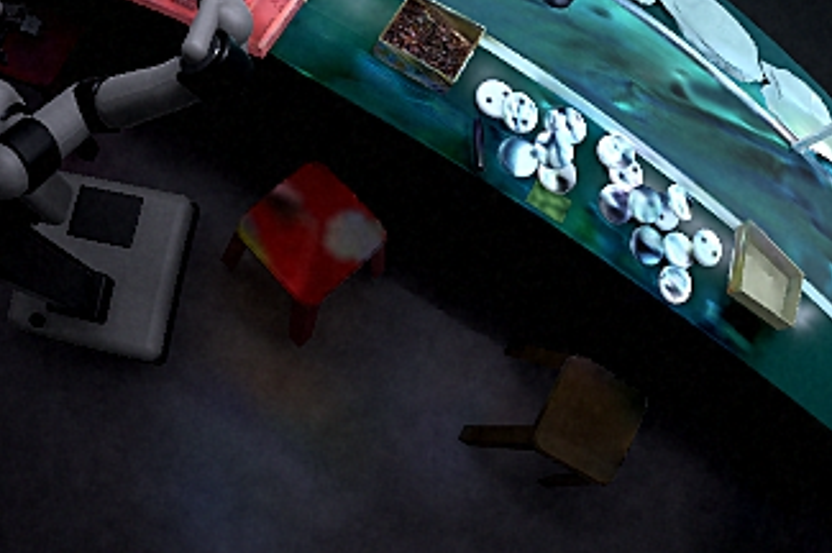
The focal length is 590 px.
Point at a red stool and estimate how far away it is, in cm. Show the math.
Pixel: (328, 224)
Edges: (261, 199), (340, 284)
Size in the image = sqrt((340 - 261)**2 + (284 - 199)**2) = 116 px
Actual size ~ 27.7 cm
Depth = focal length * actual size / size in the image = 590 * 27.7 / 116 = 140.9 cm
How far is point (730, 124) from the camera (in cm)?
133.7
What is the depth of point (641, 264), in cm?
117.3
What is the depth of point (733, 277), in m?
1.204
